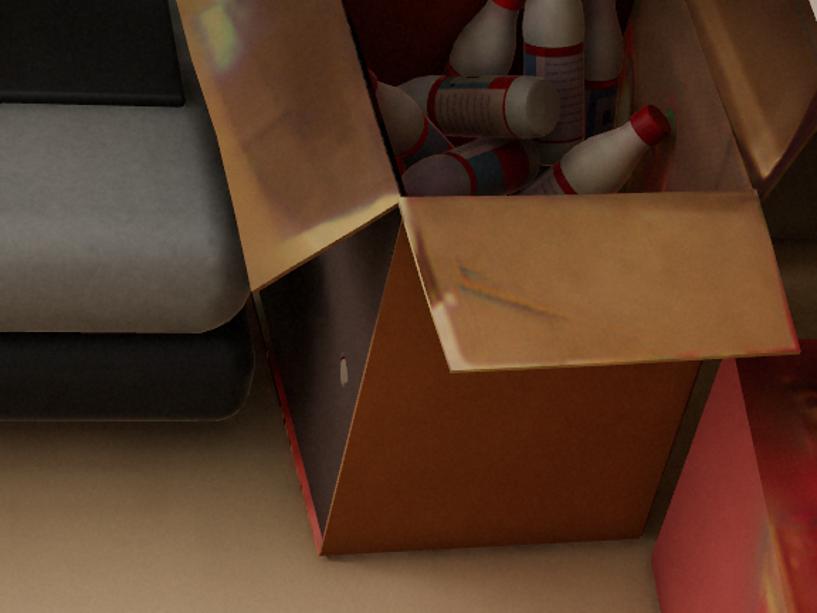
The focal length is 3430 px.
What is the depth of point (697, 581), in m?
2.167
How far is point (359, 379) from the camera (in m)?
2.118
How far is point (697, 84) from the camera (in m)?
2.173
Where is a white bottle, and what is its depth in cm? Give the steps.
Pixel: (448, 102)
Endpoints: (478, 75), (478, 137)
Span in pixels = 137 - 75 = 62 px
True span: about 4.0 cm
Depth = focal length * true span / span in pixels = 3430 * 4.0 / 62 = 221.3 cm
